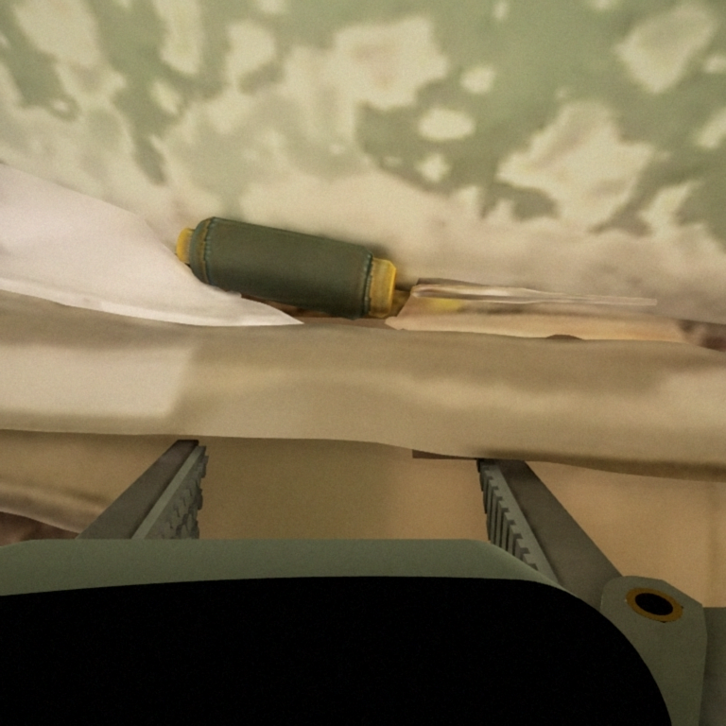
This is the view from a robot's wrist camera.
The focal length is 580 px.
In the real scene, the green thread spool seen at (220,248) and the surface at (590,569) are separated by 5 in, point to point.
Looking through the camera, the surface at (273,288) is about 6 in away.
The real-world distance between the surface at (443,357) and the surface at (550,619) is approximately 4 in.
